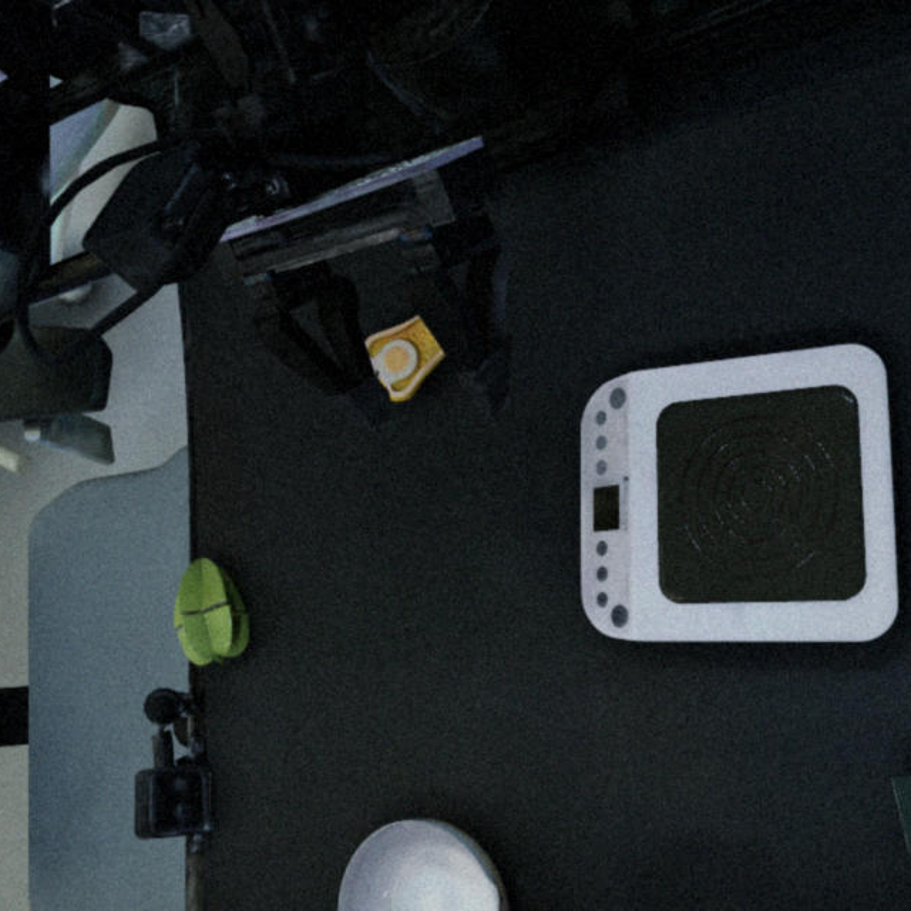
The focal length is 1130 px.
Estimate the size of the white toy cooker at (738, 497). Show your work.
True span ≈ 18.1 cm
Edges: (580, 505), (896, 490)
Span in the image = sqrt((896 - 580)^2 + (505 - 490)^2) = 316 px
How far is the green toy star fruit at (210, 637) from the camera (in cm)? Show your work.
True span ≈ 4.8 cm
Edges: (181, 645), (248, 628)
Span in the image = sqrt((248 - 181)^2 + (645 - 628)^2) = 69 px
Distance = focal length * true span / span in the image = 1130 * 4.8 / 69 = 78.6 cm
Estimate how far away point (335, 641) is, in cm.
76.9
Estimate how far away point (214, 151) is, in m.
0.451
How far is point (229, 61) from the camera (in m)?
0.458
